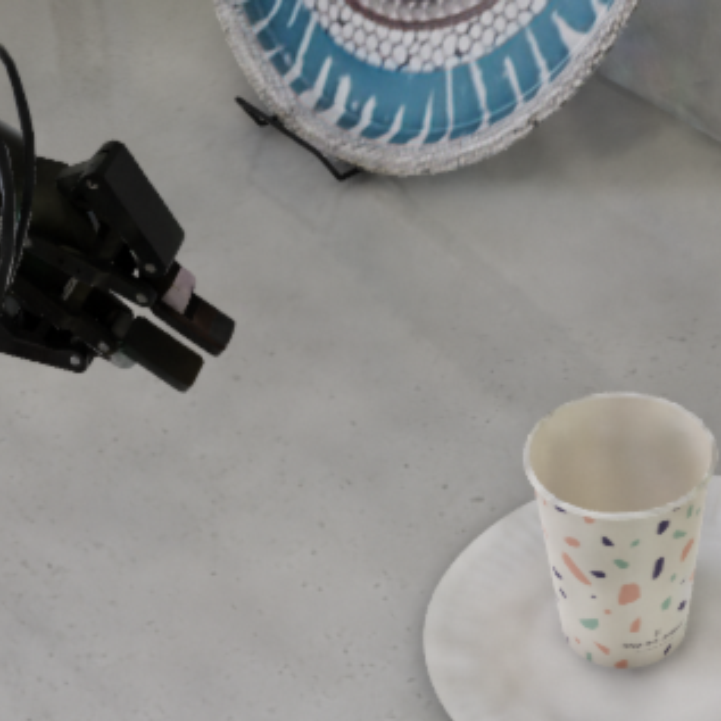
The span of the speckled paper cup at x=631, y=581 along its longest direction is 0.4 ft.
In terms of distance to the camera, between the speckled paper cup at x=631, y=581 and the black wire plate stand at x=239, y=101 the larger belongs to the black wire plate stand.
